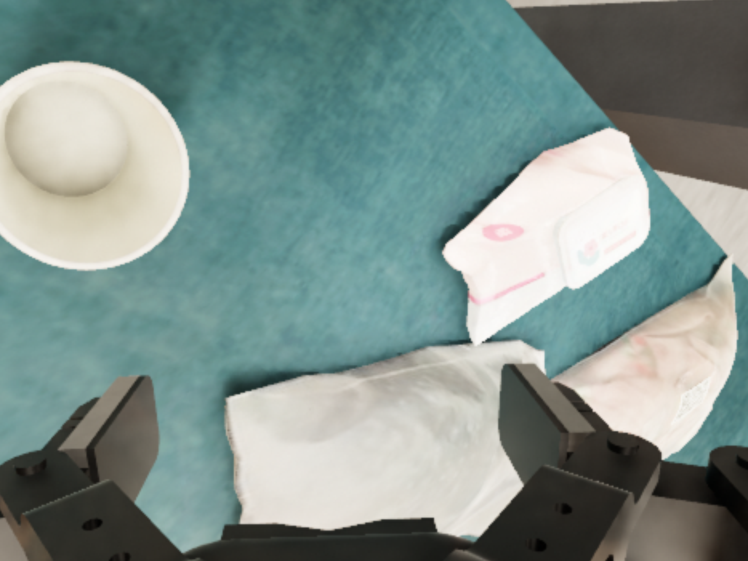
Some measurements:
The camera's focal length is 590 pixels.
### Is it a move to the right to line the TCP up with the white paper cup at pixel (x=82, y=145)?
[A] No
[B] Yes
[A]

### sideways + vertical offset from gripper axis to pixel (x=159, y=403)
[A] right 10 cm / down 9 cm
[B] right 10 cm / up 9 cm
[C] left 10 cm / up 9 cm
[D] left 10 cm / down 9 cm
[D]

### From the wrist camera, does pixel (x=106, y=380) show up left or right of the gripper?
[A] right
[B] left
[B]

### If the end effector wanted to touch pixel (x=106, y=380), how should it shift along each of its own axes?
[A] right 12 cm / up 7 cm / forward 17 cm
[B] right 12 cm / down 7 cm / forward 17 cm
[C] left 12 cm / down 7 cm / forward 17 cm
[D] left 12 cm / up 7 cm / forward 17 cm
[C]

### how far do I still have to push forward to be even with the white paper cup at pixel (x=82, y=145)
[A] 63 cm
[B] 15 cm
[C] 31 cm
[B]

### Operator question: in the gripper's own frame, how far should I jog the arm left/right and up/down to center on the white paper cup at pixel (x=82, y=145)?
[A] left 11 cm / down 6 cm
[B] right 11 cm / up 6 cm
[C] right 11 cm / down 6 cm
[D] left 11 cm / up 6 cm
[D]

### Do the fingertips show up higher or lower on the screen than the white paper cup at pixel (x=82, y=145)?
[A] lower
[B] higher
[A]

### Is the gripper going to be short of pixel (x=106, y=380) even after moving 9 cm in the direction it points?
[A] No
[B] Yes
[B]

